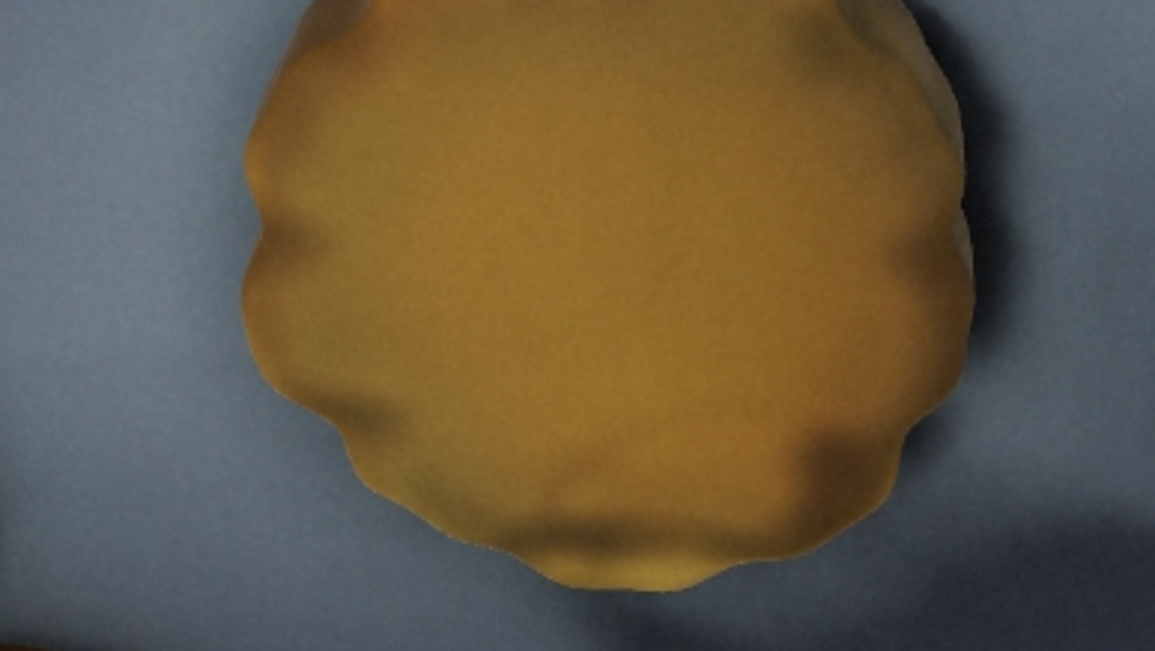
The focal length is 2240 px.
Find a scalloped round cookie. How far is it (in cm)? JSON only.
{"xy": [744, 249], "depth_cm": 13.3}
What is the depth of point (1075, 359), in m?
0.15
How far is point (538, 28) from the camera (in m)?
0.12
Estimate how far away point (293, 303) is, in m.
0.13
